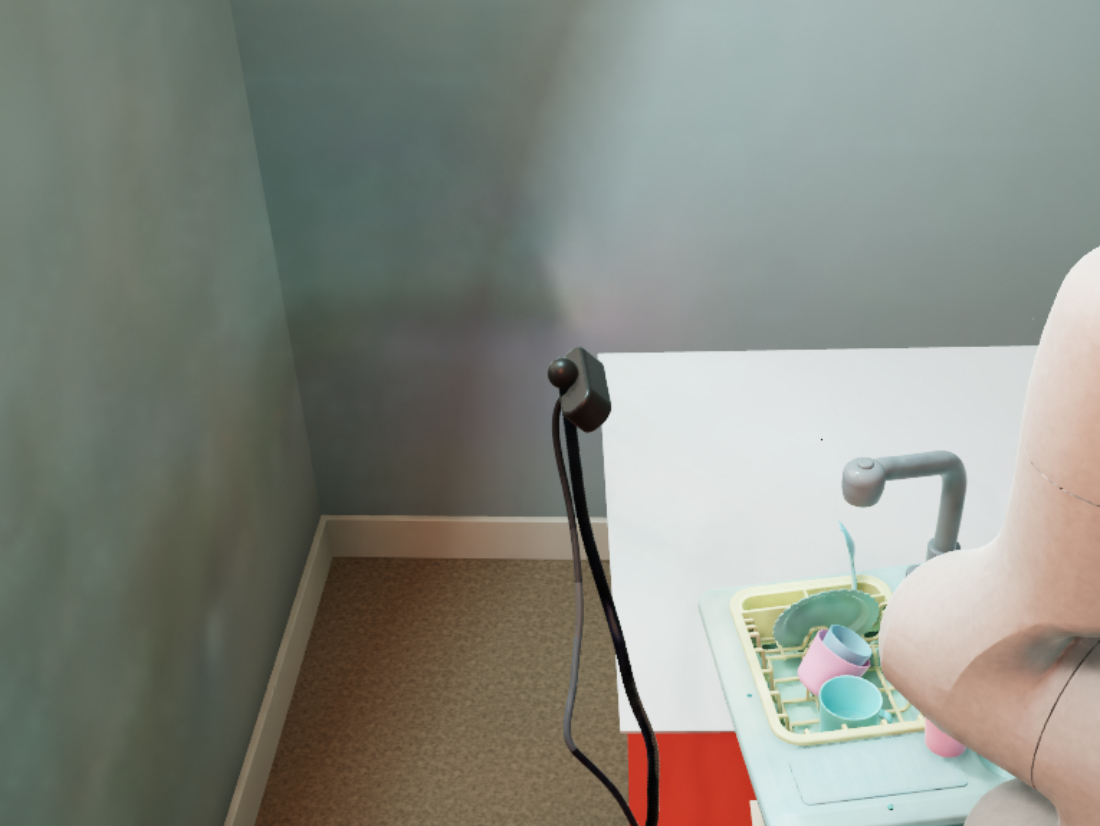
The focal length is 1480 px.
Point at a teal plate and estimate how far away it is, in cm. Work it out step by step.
Pixel: (795, 629)
Opposite edges: (775, 624), (879, 607)
Span in pixels = √((879 - 775)² + (624 - 607)²) = 105 px
True span ≈ 8.9 cm
Distance from the camera = focal length × true span / span in pixels = 1480 × 8.9 / 105 = 125.4 cm
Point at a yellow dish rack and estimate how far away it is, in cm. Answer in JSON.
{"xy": [757, 622], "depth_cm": 126.3}
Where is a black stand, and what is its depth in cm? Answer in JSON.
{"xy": [584, 392], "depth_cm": 100.2}
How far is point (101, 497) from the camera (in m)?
1.64
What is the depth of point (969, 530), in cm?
149.9
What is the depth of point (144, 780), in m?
1.77
